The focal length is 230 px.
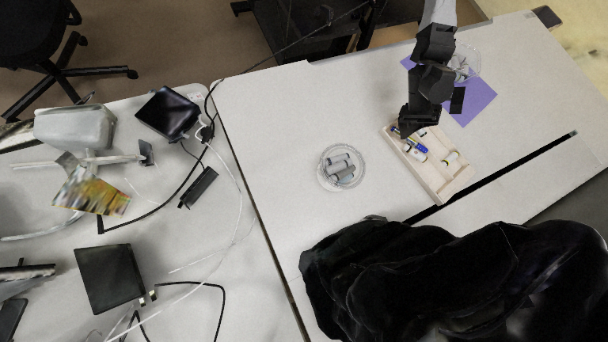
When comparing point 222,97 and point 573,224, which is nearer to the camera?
point 573,224

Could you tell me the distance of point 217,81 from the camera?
69.1 cm

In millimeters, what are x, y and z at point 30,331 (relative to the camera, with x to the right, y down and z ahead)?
(-524, 307, 447)

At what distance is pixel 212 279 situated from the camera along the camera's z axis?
0.53 meters

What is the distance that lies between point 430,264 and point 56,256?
70.4cm

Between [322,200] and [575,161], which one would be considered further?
[575,161]

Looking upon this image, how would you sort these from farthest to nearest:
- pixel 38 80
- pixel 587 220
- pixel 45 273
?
1. pixel 38 80
2. pixel 587 220
3. pixel 45 273

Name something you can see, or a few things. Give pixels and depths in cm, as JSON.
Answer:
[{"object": "small hub", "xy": [202, 180], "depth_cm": 55.3}, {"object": "black square box", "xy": [176, 119], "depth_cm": 59.3}, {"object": "snack pouch", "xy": [85, 196], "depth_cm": 42.6}, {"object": "clear round bowl", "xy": [321, 180], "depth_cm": 62.9}]

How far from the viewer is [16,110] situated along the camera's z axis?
1.14 meters

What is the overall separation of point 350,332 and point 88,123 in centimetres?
68.0

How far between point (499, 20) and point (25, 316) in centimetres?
183.8

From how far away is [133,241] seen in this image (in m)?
0.53

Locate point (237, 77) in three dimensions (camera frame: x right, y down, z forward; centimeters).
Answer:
(-20.3, -28.5, 70.9)

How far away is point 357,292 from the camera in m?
0.28

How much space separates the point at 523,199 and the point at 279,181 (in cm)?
80.9

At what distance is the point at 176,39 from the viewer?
1543mm

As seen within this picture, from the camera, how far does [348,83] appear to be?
30.87 inches

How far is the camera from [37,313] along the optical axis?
45.7 cm
